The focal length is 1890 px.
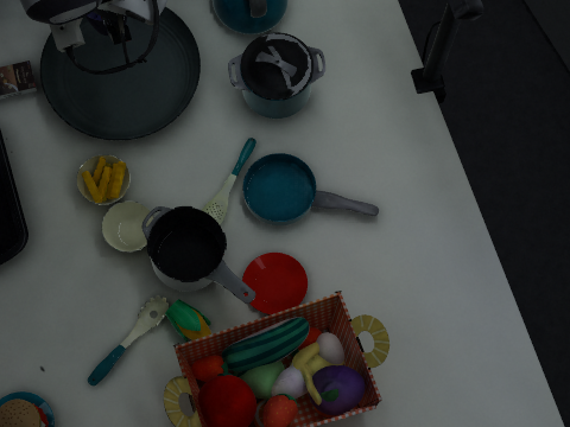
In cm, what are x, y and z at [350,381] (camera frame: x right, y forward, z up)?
(9.5, 273.6, -24.3)

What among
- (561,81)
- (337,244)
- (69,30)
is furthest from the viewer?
(561,81)

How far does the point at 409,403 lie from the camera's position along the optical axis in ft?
9.254

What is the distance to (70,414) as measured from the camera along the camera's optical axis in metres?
2.813

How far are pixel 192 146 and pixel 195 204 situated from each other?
97mm

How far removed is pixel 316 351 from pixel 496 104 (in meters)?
1.199

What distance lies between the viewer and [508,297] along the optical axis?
287.9cm

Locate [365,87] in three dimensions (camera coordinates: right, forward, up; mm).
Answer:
(127, 3000, 200)

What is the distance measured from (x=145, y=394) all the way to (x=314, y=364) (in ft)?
0.847

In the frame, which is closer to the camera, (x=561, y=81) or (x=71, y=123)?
(x=71, y=123)

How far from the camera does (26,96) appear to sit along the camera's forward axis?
9.813 feet

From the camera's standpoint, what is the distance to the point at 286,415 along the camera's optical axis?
272.6cm

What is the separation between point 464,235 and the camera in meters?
2.914

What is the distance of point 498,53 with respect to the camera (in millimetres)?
3880

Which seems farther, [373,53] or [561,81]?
[561,81]

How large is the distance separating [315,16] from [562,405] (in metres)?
1.019

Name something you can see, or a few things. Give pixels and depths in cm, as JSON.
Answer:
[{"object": "red plush apple", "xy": [221, 406], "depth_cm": 272.2}, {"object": "plush toy", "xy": [295, 383], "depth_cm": 276.6}, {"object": "teal frying pan", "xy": [265, 182], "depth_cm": 294.0}, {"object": "purple plush fruit", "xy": [329, 382], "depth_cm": 273.7}, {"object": "black pot", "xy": [183, 244], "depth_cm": 289.6}]

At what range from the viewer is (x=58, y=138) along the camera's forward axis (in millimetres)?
2967
